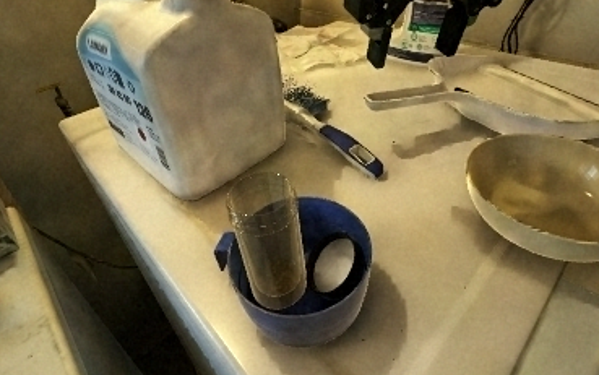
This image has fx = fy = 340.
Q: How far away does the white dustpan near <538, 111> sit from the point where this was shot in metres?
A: Around 0.450 m.
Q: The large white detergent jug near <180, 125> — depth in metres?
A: Looks like 0.319 m.
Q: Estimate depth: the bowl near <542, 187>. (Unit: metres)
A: That's 0.336 m.
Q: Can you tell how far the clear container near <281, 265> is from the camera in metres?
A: Somewhere near 0.248 m.
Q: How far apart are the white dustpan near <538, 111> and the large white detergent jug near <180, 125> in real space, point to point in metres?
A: 0.462 m
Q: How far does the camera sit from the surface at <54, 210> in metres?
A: Around 0.888 m.
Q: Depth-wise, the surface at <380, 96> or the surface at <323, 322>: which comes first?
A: The nearer one is the surface at <323, 322>.
